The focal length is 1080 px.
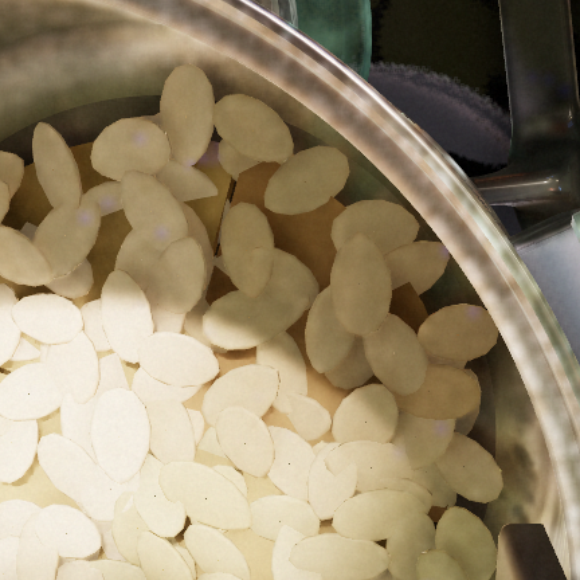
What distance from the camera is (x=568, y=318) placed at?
13.2 centimetres

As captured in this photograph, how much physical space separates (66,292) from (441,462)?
0.084 metres

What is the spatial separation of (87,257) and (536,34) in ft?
0.364

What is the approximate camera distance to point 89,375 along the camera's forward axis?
22.7 centimetres

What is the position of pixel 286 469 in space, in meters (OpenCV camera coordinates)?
(-0.001, 0.037, 0.220)

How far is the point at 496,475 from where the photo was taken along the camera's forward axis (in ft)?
0.685

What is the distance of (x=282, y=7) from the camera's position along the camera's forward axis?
266 mm

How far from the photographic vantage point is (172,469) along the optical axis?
0.223 m

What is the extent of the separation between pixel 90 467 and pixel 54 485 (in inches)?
0.47

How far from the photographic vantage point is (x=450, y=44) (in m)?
0.274

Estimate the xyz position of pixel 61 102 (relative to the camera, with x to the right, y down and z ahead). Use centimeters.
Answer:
(-4.6, -3.7, 22.4)

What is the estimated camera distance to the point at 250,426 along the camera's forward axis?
0.712ft

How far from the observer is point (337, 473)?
0.708ft

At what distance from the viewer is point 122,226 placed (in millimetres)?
222

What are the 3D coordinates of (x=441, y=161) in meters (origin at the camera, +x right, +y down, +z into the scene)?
(0.016, -0.014, 0.117)
